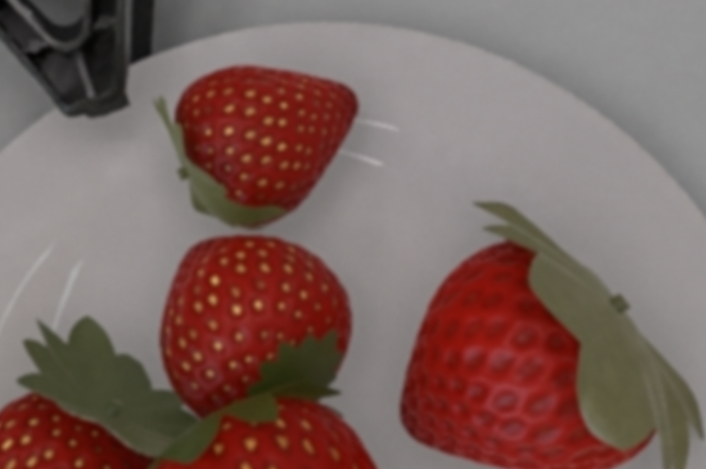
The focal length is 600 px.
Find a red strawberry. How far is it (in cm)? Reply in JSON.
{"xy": [494, 398], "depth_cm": 7.6}
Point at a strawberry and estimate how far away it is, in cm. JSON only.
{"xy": [245, 333], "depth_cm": 8.6}
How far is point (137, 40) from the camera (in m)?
0.151
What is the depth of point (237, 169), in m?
0.104
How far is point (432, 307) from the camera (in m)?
0.089
